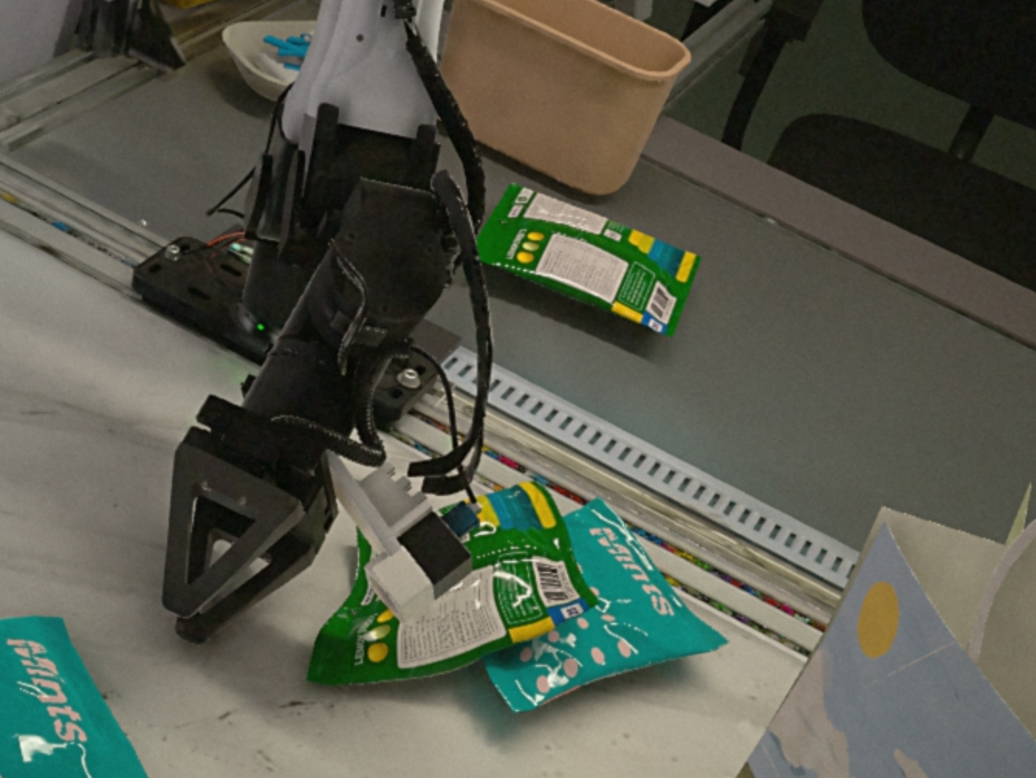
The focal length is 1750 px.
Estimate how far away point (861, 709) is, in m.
0.679
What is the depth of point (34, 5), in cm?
127.9
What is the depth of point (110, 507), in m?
0.966
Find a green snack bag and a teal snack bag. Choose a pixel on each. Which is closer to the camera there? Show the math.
Green snack bag: at (564, 247), depth ≈ 126.0 cm
Teal snack bag: at (47, 738), depth ≈ 78.0 cm
Comparison: 78.0 < 126.0
Answer: teal snack bag
